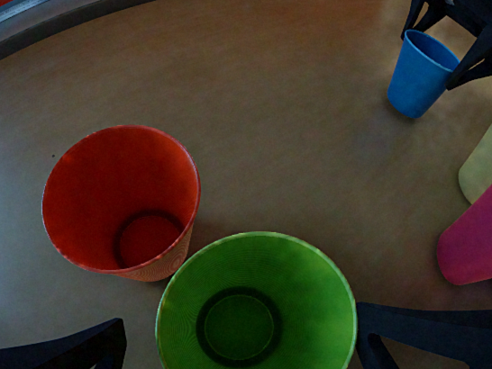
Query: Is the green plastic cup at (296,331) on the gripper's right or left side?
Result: right
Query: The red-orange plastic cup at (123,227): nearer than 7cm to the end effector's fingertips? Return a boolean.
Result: false
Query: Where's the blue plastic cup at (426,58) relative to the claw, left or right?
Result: right
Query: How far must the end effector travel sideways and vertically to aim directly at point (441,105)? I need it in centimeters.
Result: right 31.2cm, up 12.8cm
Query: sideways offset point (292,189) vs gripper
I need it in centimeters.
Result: right 5.3cm
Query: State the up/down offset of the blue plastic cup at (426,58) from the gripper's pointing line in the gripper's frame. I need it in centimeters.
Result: up 15.4cm
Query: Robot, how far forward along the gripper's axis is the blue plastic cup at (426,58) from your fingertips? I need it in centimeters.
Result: 10.7cm
